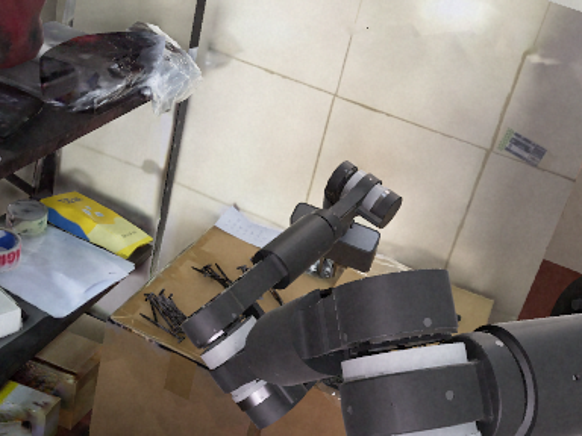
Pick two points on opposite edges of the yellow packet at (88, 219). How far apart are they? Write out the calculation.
Real span: about 23.1 cm
Edge pixels: (44, 198), (141, 246)
Span in the image = sqrt((141 - 44)^2 + (246 - 198)^2) = 108 px
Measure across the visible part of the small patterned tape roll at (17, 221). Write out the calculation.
Real span: about 7.7 cm
Edge pixels: (6, 216), (46, 216)
Span in the image = 46 - 6 = 40 px
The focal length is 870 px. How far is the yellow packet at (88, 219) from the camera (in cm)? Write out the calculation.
Depth = focal length * real span / span in the image = 870 * 23.1 / 108 = 186.1 cm
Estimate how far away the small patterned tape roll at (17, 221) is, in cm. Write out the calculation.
Depth = focal length * real span / span in the image = 870 * 7.7 / 40 = 167.5 cm
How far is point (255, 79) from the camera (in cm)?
168.9
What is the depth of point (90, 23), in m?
1.76
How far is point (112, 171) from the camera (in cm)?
188.3
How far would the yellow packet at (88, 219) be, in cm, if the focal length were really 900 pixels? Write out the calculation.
Depth = focal length * real span / span in the image = 900 * 23.1 / 108 = 192.5 cm
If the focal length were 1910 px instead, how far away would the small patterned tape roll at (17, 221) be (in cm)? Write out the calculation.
Depth = focal length * real span / span in the image = 1910 * 7.7 / 40 = 367.7 cm
